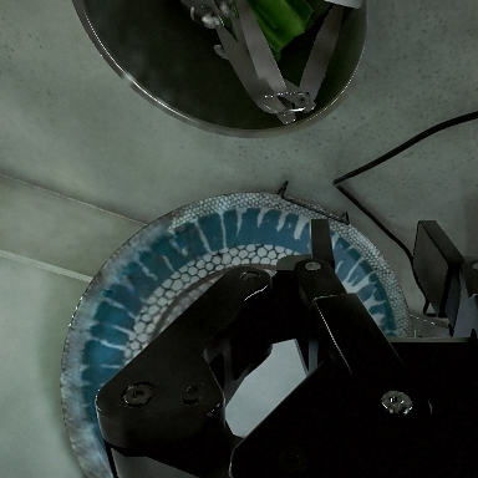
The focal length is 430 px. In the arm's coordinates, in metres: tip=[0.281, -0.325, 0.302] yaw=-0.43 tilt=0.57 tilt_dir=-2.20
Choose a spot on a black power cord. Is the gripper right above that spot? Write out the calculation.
Black power cord: at (447, 123)
Going straight down, the gripper lands: above the image
Offset right in the image ≈ 0.072 m
Offset up in the image ≈ -0.102 m
Image right, in the arm's axes = (cos(yaw), sin(yaw)) = (cos(-0.43), sin(-0.43)) = (0.909, -0.417)
Image up, in the arm's axes = (-sin(yaw), cos(yaw)) = (0.417, 0.909)
Move = offset right · image right + offset up · image up = 0.072 · (0.909, -0.417) + (-0.102) · (0.417, 0.909) = (0.023, -0.123) m
New position = tip + move = (0.281, -0.325) + (0.023, -0.123) = (0.304, -0.448) m
Length of the move = √(0.023² + (-0.123)²) = 0.125 m
Lined up (within 0.02 m)? 0.125 ≥ 0.02, so no
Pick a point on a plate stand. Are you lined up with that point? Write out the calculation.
Plate stand: at (285, 186)
Going straight down, the gripper lands: above the image
Offset right in the image ≈ -0.072 m
Offset up in the image ≈ -0.237 m
Image right, in the arm's axes = (cos(yaw), sin(yaw)) = (cos(-0.43), sin(-0.43)) = (0.909, -0.417)
Image up, in the arm's axes = (-sin(yaw), cos(yaw)) = (0.417, 0.909)
Move = offset right · image right + offset up · image up = -0.072 · (0.909, -0.417) + (-0.237) · (0.417, 0.909) = (-0.164, -0.185) m
New position = tip + move = (0.281, -0.325) + (-0.164, -0.185) = (0.117, -0.510) m
Length of the move = √((-0.164)² + (-0.185)²) = 0.247 m
Lined up (within 0.02 m)? 0.247 ≥ 0.02, so no
